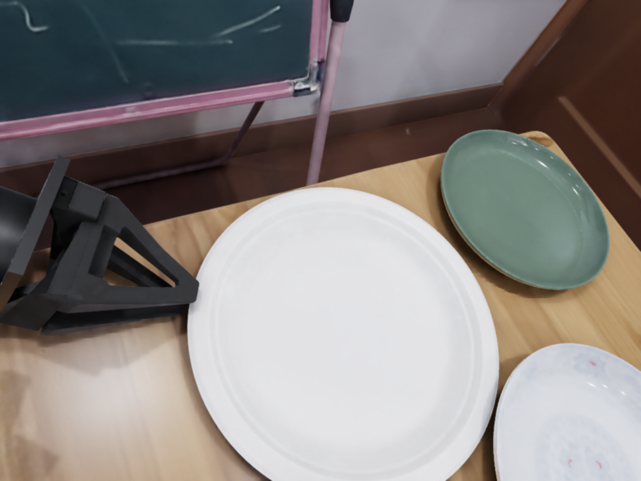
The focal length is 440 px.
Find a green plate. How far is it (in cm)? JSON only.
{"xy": [526, 190], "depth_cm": 45.1}
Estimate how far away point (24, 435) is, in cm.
25.2
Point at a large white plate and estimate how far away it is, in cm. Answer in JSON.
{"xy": [309, 364], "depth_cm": 31.3}
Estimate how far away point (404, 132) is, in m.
1.474
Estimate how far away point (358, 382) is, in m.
0.315
